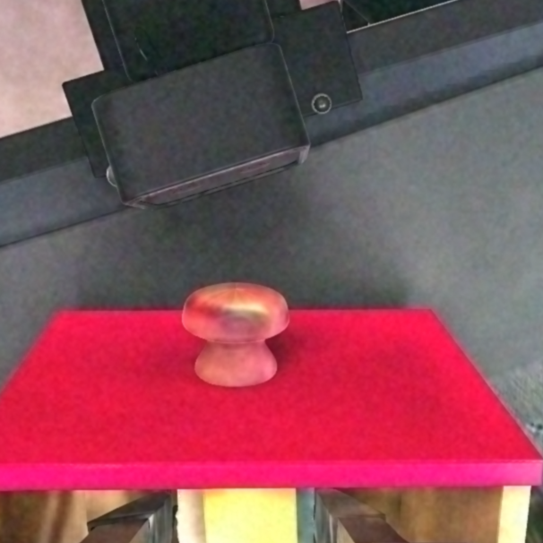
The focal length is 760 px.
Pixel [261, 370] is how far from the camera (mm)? 173
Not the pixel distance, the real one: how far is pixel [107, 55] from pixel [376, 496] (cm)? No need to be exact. 15
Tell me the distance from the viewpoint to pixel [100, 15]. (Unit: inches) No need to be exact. 8
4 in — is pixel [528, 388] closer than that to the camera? no
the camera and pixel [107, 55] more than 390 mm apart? no
